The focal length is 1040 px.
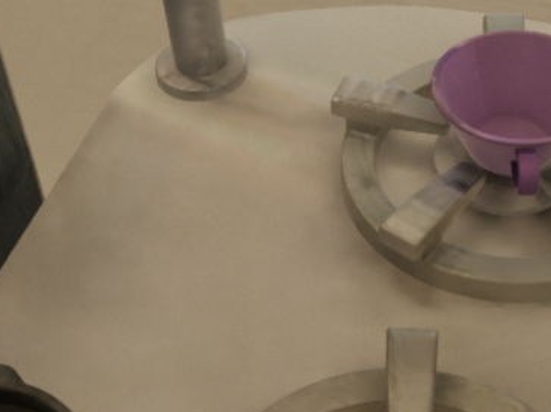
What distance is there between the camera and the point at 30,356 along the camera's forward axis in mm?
367

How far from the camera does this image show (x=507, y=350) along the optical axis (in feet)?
1.161

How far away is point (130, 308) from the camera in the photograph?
14.91 inches

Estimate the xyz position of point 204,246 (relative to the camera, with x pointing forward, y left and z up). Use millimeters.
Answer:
(397, 27, -16)

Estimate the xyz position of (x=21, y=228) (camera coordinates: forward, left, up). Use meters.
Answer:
(0.530, 0.128, -0.012)

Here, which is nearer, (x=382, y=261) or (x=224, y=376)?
(x=224, y=376)

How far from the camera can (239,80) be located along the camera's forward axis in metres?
0.458

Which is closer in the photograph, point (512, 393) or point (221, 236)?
point (512, 393)

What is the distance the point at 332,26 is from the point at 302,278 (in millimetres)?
150

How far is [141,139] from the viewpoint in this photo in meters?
0.441

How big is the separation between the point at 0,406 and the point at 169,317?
113 millimetres

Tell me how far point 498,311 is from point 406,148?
87 mm

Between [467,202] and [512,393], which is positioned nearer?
[512,393]

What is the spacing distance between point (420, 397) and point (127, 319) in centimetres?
11.6

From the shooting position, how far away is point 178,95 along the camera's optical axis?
1.493 feet

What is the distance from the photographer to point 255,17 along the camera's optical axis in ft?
1.617

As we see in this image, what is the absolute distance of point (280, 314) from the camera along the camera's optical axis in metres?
0.372
